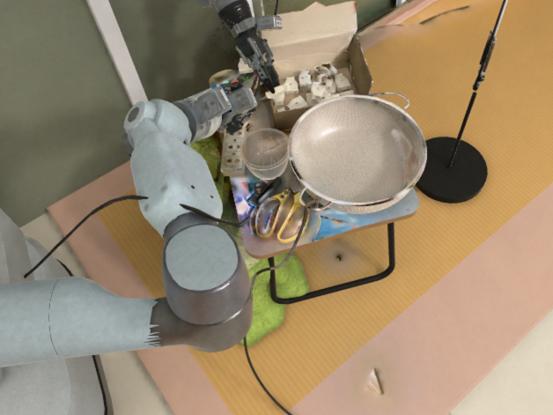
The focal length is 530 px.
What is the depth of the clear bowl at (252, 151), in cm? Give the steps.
True span ≈ 11.4 cm
Edges: (264, 127), (264, 179)
Apparent span = 179 - 127 = 52 px
Depth = focal length × true span / apparent span = 530 × 11.4 / 52 = 116.2 cm
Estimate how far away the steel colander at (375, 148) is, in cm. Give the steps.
True span ≈ 28.5 cm
Edges: (293, 169), (424, 137)
Apparent span = √((424 - 293)² + (169 - 137)²) = 135 px
Depth = focal length × true span / apparent span = 530 × 28.5 / 135 = 111.9 cm
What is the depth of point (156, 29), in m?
1.347
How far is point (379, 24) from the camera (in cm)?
191.9
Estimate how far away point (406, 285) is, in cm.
135.5
